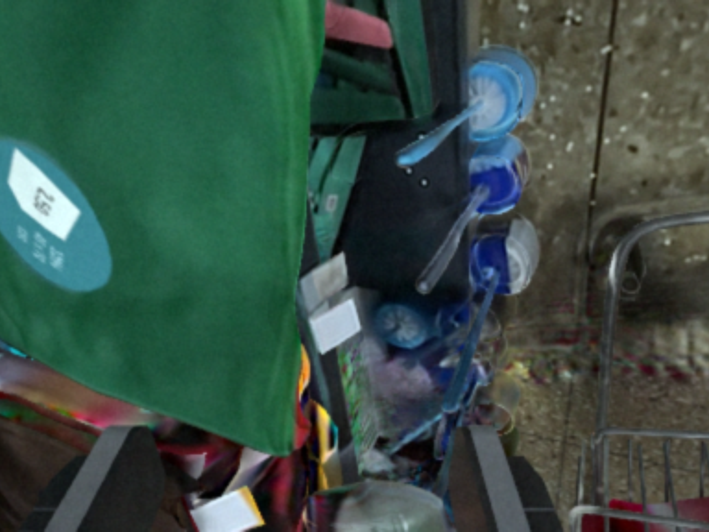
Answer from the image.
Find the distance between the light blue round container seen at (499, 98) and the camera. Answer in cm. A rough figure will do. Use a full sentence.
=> The light blue round container seen at (499, 98) is at a depth of 62 centimeters.
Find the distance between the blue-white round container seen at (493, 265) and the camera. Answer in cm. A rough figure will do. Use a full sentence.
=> The blue-white round container seen at (493, 265) is at a depth of 73 centimeters.
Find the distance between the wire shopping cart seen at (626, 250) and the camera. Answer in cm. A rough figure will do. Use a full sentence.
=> The wire shopping cart seen at (626, 250) is at a depth of 61 centimeters.
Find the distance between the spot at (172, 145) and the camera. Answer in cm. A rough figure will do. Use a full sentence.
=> The spot at (172, 145) is at a depth of 16 centimeters.
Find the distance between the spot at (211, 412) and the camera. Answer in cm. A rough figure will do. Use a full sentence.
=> The spot at (211, 412) is at a depth of 22 centimeters.
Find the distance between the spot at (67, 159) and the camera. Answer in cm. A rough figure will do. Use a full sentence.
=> The spot at (67, 159) is at a depth of 18 centimeters.
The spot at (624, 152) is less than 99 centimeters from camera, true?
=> yes
